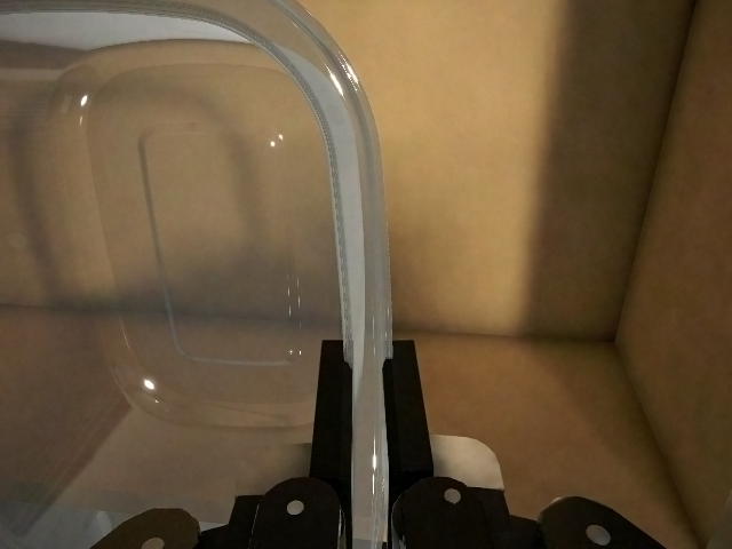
Does the spot at [392, 73] appear deeper in the image than the spot at [413, 428]? -> yes
Along the viewing direction, how far away is the spot at [511, 302] (centimeters)? No need to be exact. -> 28 cm, roughly.
camera to the spot at [652, 181] distance pls
(Unit: centimeters) No need to be exact. -> Around 24 cm.
how far away is the spot at [511, 302] from the spot at [413, 428]
(Unit: centimeters) No need to be exact. -> ~19 cm
